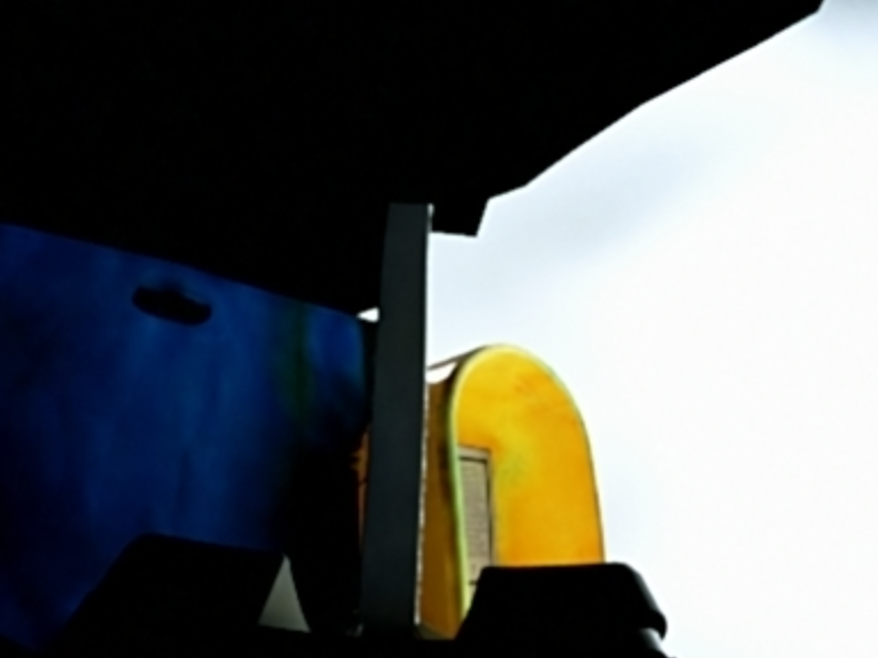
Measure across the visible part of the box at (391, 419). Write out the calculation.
Actual span ≈ 1.6 cm
Edges: (370, 419), (424, 421)
Span in the image = sqrt((424 - 370)^2 + (421 - 419)^2) = 54 px
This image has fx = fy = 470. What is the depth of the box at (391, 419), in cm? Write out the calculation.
Distance = focal length * actual span / span in the image = 470 * 1.6 / 54 = 13.9 cm
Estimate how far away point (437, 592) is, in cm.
28.4
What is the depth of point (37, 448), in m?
0.240
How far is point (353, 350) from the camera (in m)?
0.448
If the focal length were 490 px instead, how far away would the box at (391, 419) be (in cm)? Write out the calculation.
Distance = focal length * actual span / span in the image = 490 * 1.6 / 54 = 14.5 cm
